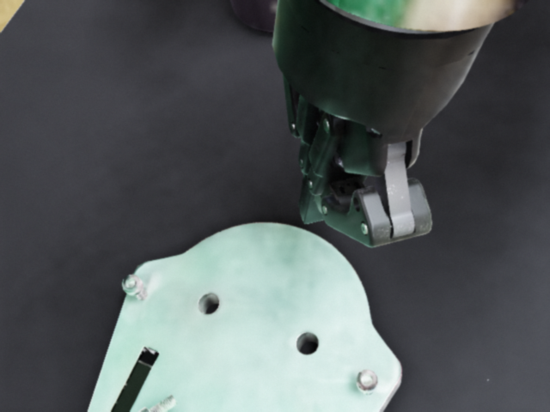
- distance from camera to the bolt at (x=129, y=285): 42.8 centimeters.
- the spot at pixel (x=473, y=328) distance from viewpoint: 42.4 centimeters.
- the spot at pixel (x=467, y=259) camera distance: 44.6 centimeters.
- camera depth of the spot at pixel (x=499, y=341): 41.8 centimeters.
- nearer of the spot at pixel (x=283, y=238) and the spot at pixel (x=180, y=79): The spot at pixel (x=283, y=238).
- closer to camera (the spot at pixel (x=492, y=193) vs the spot at pixel (x=346, y=148)): The spot at pixel (x=346, y=148).
